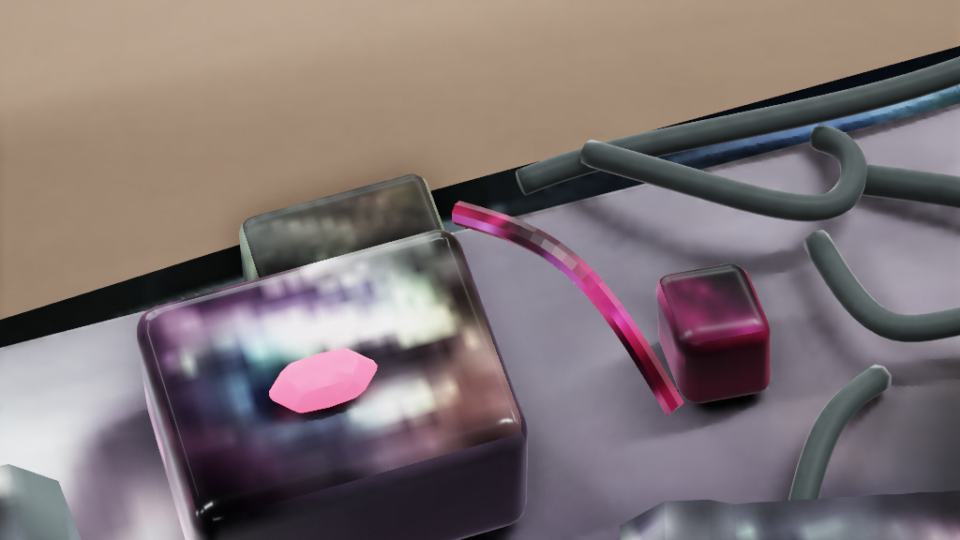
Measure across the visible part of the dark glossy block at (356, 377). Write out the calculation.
Actual span ≈ 5.2 cm
Opposite edges: (155, 435), (494, 338)
Span in the image = √((494 − 155)² + (435 − 338)²) = 353 px
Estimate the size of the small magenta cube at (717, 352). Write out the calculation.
Actual span ≈ 2.1 cm
Opposite edges: (702, 268), (726, 398)
Span in the image = √((726 − 702)² + (398 − 268)²) = 132 px
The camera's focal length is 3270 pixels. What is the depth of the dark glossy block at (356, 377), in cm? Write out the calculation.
Depth = focal length × actual span / span in the image = 3270 × 5.2 / 353 = 48.2 cm
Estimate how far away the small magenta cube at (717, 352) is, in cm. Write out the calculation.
Depth = focal length × actual span / span in the image = 3270 × 2.1 / 132 = 52.0 cm
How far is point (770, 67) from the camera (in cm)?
53.4
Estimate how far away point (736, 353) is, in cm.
49.3
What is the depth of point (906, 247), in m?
0.521
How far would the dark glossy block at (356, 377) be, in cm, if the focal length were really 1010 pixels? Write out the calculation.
Depth = focal length × actual span / span in the image = 1010 × 5.2 / 353 = 14.9 cm
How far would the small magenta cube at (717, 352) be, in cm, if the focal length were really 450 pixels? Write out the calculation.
Depth = focal length × actual span / span in the image = 450 × 2.1 / 132 = 7.2 cm
